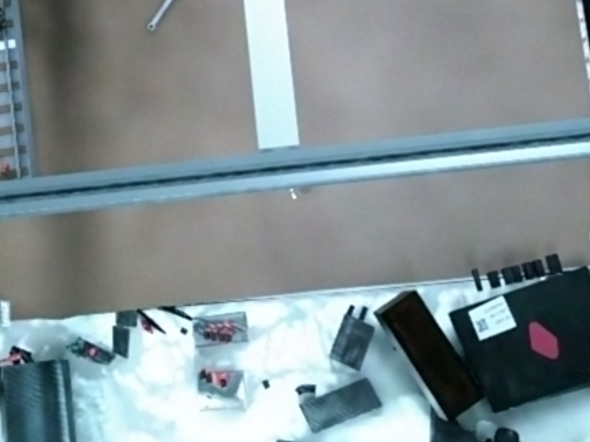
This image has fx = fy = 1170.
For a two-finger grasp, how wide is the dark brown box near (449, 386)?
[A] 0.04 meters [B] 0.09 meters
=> B
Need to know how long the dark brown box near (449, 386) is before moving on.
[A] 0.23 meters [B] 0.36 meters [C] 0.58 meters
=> A
